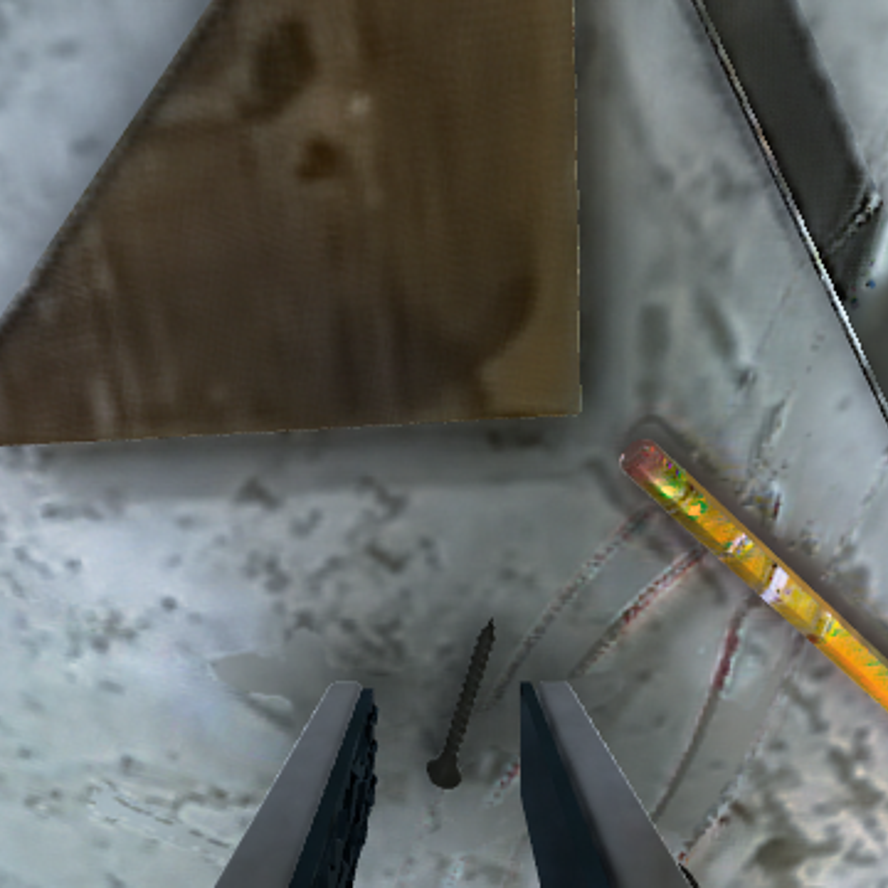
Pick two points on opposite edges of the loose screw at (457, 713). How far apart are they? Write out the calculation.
Real size ≈ 3.3 cm
Endpoints: (440, 786), (477, 636)
Size in pixels = √((477 - 440)² + (786 - 636)²) = 154 px
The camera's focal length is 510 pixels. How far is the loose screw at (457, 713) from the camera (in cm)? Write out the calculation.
Distance from the camera = focal length × real size / size in pixels = 510 × 3.3 / 154 = 10.9 cm
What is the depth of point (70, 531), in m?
0.099
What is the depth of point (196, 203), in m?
0.068
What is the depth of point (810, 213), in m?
0.084
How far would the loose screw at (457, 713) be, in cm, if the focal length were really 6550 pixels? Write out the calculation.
Distance from the camera = focal length × real size / size in pixels = 6550 × 3.3 / 154 = 140.4 cm
